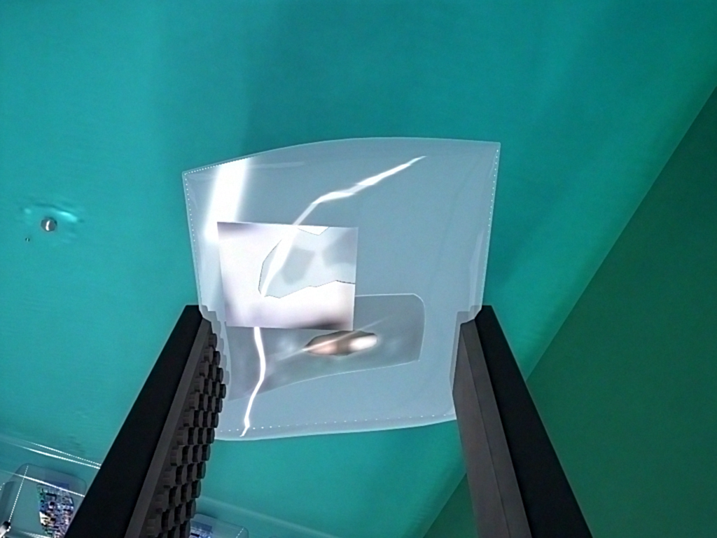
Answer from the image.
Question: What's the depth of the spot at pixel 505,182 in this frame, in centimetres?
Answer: About 13.0 centimetres from the camera.

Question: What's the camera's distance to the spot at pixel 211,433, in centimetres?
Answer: Roughly 11.4 centimetres.

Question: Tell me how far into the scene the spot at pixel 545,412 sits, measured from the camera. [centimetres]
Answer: 17.4 centimetres from the camera.

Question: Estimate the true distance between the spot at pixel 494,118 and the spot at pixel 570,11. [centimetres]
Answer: It's about 2.4 centimetres.

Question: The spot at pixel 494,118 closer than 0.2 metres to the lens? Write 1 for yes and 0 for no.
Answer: 1

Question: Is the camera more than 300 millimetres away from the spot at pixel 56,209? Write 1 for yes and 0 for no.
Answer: 0

